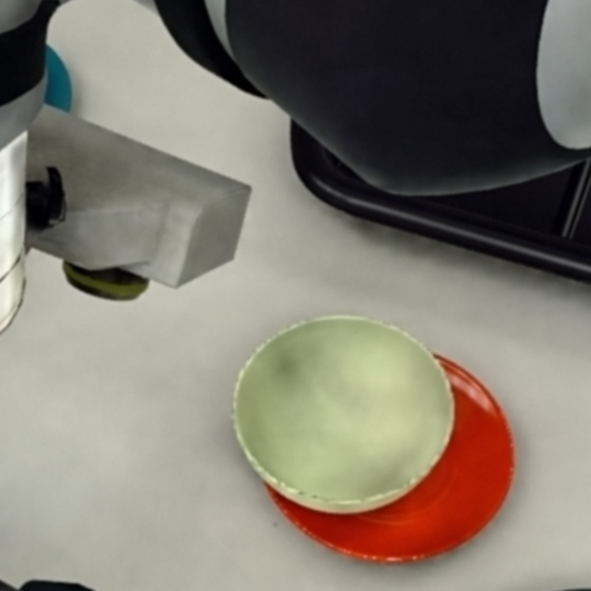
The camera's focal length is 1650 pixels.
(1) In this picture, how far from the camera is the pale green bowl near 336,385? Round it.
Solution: 65cm
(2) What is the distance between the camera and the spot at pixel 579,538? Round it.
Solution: 62cm
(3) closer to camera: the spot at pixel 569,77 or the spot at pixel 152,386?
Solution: the spot at pixel 569,77
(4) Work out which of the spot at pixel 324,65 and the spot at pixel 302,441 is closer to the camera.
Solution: the spot at pixel 324,65
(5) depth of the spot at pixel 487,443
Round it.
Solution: 64cm
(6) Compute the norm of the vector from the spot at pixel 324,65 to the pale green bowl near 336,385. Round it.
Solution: 37cm
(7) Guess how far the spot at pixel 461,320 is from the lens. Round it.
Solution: 69cm
